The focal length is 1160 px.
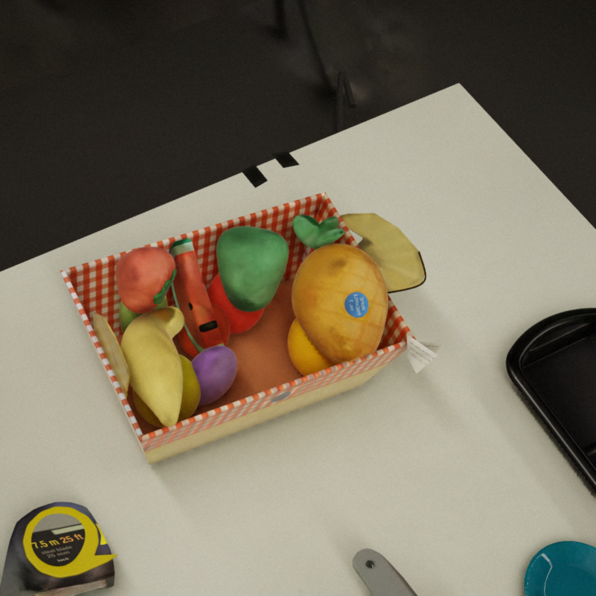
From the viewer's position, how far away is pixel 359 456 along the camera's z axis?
1.058 m

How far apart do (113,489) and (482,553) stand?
328 mm

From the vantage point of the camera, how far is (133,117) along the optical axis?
226.4 cm

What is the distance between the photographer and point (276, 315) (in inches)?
44.32

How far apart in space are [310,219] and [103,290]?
0.637 ft

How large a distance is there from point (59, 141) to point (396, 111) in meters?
1.051

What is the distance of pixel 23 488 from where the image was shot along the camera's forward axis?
3.236 feet

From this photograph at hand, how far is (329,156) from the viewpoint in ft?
4.127

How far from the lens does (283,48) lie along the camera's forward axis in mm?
2443

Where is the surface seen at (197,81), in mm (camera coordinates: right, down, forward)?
(-204, -437, 2347)

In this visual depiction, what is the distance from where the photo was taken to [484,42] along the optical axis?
2561 mm

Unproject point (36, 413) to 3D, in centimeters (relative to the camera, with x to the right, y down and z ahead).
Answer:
(-23.0, 10.2, 102.7)

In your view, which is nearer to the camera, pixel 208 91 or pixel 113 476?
pixel 113 476

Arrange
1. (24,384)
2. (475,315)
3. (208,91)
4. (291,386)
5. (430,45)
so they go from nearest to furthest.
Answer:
(291,386), (24,384), (475,315), (208,91), (430,45)

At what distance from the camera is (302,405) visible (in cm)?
106.8

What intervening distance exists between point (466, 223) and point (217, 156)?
42.45 inches

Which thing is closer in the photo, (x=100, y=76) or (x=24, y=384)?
(x=24, y=384)
